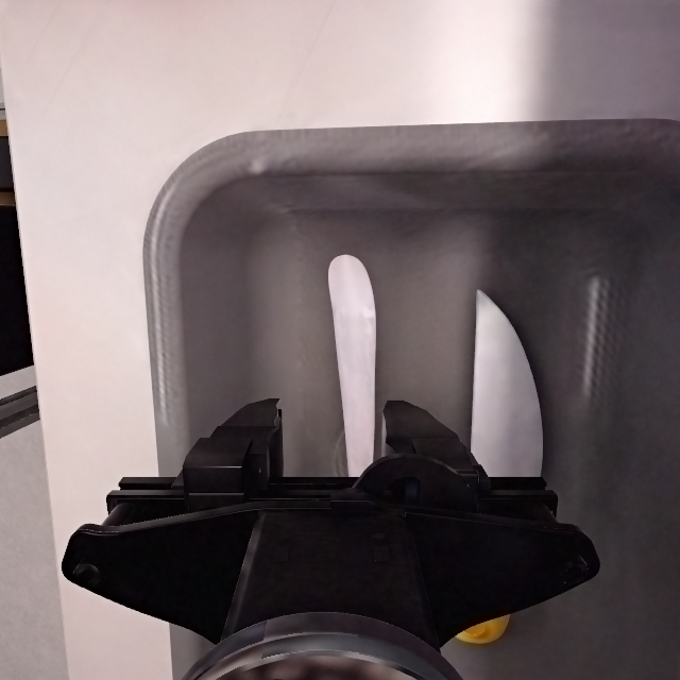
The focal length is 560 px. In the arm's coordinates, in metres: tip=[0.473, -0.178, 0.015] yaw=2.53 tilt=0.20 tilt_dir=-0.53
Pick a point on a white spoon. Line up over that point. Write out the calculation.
White spoon: at (353, 358)
Spot straight below the gripper: (359, 390)
Offset right in the image ~ -0.002 m
Offset up in the image ~ 0.012 m
Image right, in the arm's axes = (cos(yaw), sin(yaw)) = (cos(2.53), sin(2.53)) = (-0.819, 0.574)
Image up, in the arm's axes = (-sin(yaw), cos(yaw)) = (-0.574, -0.819)
Move = offset right * image right + offset up * image up = -0.002 * (-0.819, 0.574) + 0.012 * (-0.574, -0.819) = (-0.005, -0.011) m
New position = tip + move = (0.473, -0.178) + (-0.005, -0.011) = (0.468, -0.189) m
Distance to move = sqrt((-0.005)**2 + (-0.011)**2) = 0.012 m
Lined up before the move (within 0.02 m)? 0.012 < 0.02, so yes
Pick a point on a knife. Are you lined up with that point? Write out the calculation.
Knife: at (495, 420)
Spot straight below the gripper: (359, 390)
Offset right in the image ~ 0.052 m
Offset up in the image ~ -0.008 m
Image right, in the arm's axes = (cos(yaw), sin(yaw)) = (cos(2.53), sin(2.53)) = (-0.819, 0.574)
Image up, in the arm's axes = (-sin(yaw), cos(yaw)) = (-0.574, -0.819)
Move = offset right * image right + offset up * image up = 0.052 * (-0.819, 0.574) + (-0.008) * (-0.574, -0.819) = (-0.038, 0.036) m
New position = tip + move = (0.473, -0.178) + (-0.038, 0.036) = (0.435, -0.142) m
Distance to move = sqrt((-0.038)**2 + 0.036**2) = 0.052 m
Lined up (within 0.02 m)? 0.052 >= 0.02, so no
